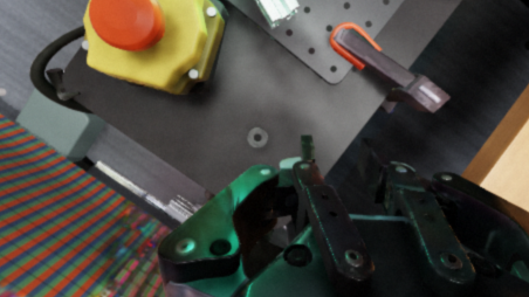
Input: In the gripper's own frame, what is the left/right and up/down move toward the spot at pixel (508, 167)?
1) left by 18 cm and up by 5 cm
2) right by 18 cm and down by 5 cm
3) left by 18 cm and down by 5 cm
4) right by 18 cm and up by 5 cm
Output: 2)
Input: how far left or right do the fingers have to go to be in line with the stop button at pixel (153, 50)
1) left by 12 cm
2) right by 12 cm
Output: 1)
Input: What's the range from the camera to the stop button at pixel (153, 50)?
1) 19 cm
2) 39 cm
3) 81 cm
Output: 1)
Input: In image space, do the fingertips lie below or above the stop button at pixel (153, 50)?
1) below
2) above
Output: 1)
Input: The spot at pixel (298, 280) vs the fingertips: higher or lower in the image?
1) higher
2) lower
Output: 2)
